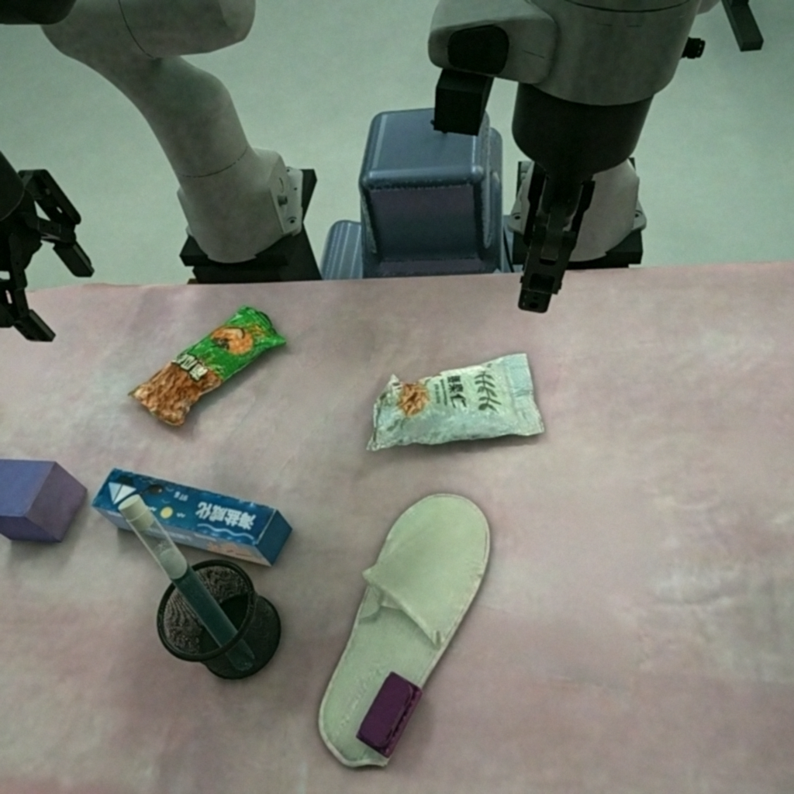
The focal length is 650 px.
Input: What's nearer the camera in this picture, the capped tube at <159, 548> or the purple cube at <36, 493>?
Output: The capped tube
